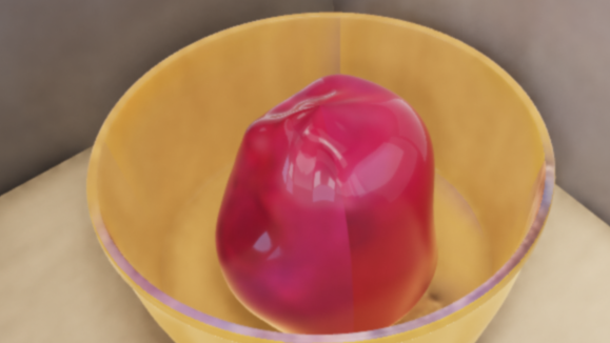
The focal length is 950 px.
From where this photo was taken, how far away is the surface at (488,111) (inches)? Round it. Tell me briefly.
Maybe 7 inches.
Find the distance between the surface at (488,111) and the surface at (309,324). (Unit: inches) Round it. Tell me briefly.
About 2 inches.
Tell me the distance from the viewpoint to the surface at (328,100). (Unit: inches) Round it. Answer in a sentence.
The surface at (328,100) sits about 6 inches away.
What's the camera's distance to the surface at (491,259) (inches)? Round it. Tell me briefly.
7 inches, roughly.
